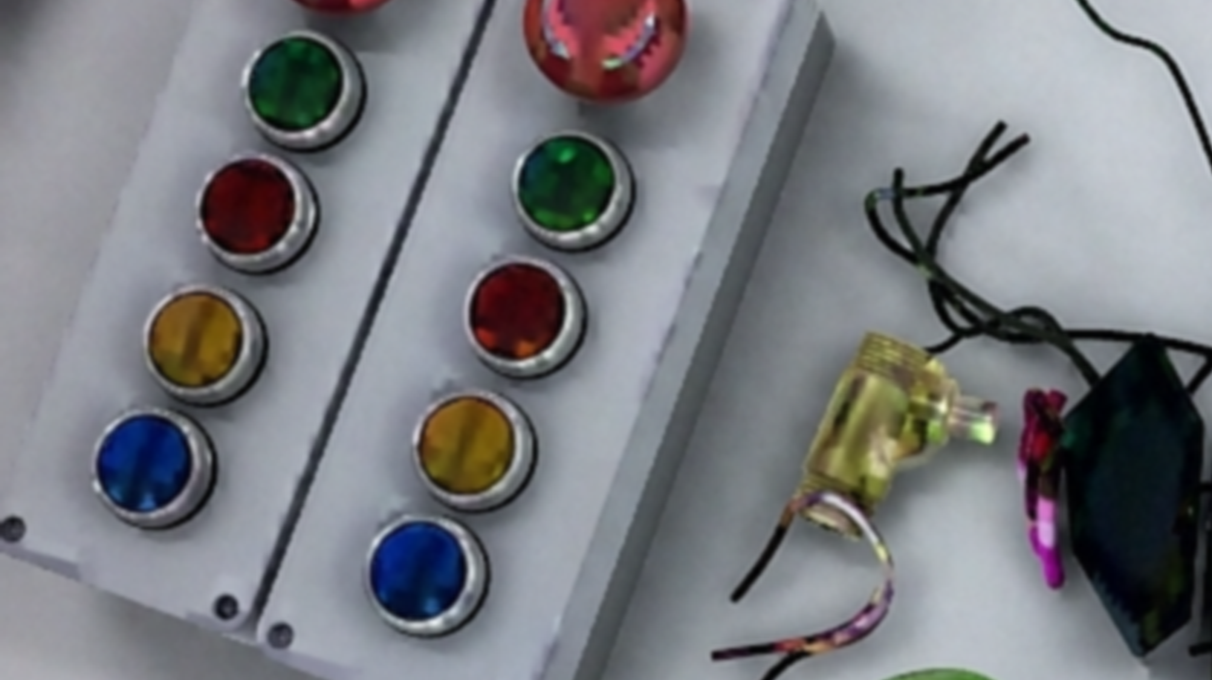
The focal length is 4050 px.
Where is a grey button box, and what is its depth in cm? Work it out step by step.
Position in the image: (470, 461)
Endpoints: (399, 259), (714, 376)
Apparent size = sqrt((714 - 399)^2 + (376 - 259)^2) = 336 px
Physical size ≈ 8.8 cm
Distance = focal length * physical size / apparent size = 4050 * 8.8 / 336 = 106.1 cm
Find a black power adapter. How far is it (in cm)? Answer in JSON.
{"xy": [1129, 452], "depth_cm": 99.0}
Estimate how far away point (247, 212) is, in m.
0.99
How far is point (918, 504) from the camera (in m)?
1.03
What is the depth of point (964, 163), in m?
1.04
